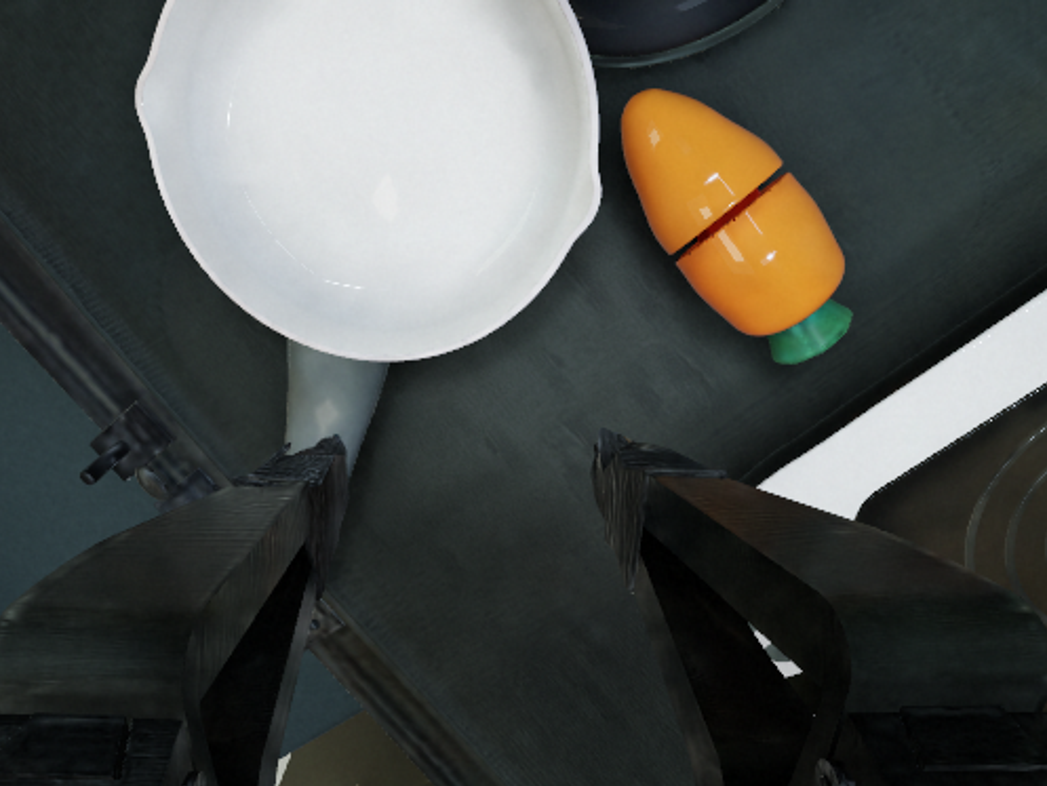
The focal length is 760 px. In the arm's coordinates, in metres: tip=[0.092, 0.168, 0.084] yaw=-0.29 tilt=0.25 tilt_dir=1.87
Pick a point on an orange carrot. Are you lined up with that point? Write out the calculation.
Orange carrot: pixel (757, 279)
Where the gripper would land: (499, 329)
Error right in the picture ~ 0.065 m
Error up in the picture ~ 0.025 m
Picture right, in the arm's axes = (cos(yaw), sin(yaw)) = (cos(-0.29), sin(-0.29)) = (0.958, -0.286)
Picture up, in the arm's axes = (-sin(yaw), cos(yaw)) = (0.286, 0.958)
Move = error right * picture right + error up * picture up = 0.065 * (0.958, -0.286) + 0.025 * (0.286, 0.958) = (0.069, 0.005) m
New position = tip + move = (0.092, 0.168) + (0.069, 0.005) = (0.161, 0.173) m
Distance to move = sqrt(0.069**2 + 0.005**2) = 0.069 m
Lined up (within 0.02 m)? 0.069 >= 0.02, so no
